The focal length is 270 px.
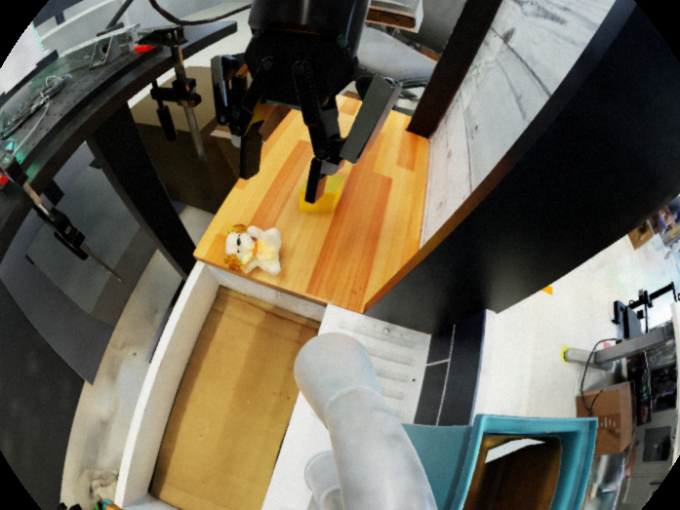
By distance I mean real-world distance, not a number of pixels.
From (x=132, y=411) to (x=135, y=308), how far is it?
35.5 cm

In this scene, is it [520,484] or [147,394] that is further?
[147,394]

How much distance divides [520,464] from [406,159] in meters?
0.40

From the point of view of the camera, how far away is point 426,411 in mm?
208

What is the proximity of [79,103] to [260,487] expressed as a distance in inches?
20.63

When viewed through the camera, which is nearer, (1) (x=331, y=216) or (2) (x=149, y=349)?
(1) (x=331, y=216)

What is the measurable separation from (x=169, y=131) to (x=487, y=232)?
51.7 centimetres

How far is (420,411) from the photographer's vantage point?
0.718 ft

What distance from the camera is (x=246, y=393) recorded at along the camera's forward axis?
11.57 inches

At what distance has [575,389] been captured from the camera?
2.692ft

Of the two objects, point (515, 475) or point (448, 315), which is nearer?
point (515, 475)

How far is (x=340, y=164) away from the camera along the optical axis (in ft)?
0.60

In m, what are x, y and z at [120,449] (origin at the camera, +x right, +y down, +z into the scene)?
(-0.712, 0.622, 0.496)

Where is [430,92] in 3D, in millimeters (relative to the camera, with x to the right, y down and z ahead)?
(142, -257, 354)

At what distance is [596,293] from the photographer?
3.689ft

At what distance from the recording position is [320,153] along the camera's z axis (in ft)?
0.55

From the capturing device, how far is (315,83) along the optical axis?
144 millimetres
